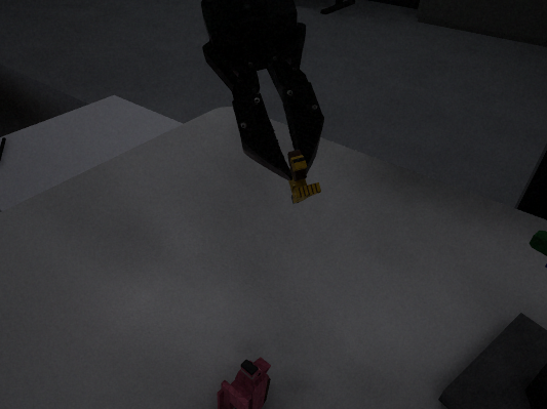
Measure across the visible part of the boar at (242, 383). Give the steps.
Physical size ~ 3.6 cm
Edge pixels: (221, 383), (269, 383)
Size in the image = 269 - 221 = 48 px
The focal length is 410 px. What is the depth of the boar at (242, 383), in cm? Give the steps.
Distance = focal length * physical size / size in the image = 410 * 3.6 / 48 = 30.8 cm
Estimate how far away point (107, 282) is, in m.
0.408
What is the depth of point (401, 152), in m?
2.138
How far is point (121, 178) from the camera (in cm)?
54.8
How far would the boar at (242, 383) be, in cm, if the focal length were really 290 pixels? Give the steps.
Distance = focal length * physical size / size in the image = 290 * 3.6 / 48 = 21.8 cm
